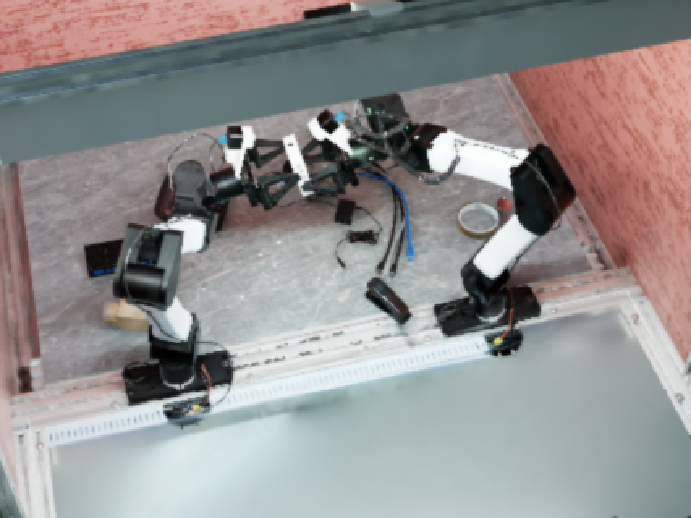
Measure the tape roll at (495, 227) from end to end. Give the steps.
Real size ~ 9.3 cm
Opposite edges: (456, 220), (499, 220)
Apparent size = 499 - 456 = 43 px
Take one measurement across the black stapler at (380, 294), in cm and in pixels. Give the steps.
Real size ~ 10.5 cm
Opposite edges: (367, 281), (405, 320)
Apparent size = sqrt((405 - 367)**2 + (320 - 281)**2) = 54 px
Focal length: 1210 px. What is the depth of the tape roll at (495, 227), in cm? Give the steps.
Distance from the camera = focal length * real size / apparent size = 1210 * 9.3 / 43 = 261.7 cm
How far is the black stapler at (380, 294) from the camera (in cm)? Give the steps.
Distance from the camera = focal length * real size / apparent size = 1210 * 10.5 / 54 = 235.3 cm
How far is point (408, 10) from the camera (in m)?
1.465
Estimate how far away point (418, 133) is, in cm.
216.1
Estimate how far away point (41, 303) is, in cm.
241.8
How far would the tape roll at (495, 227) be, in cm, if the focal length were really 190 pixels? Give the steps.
Distance from the camera = focal length * real size / apparent size = 190 * 9.3 / 43 = 41.1 cm
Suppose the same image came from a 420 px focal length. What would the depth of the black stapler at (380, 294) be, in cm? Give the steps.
Distance from the camera = focal length * real size / apparent size = 420 * 10.5 / 54 = 81.7 cm
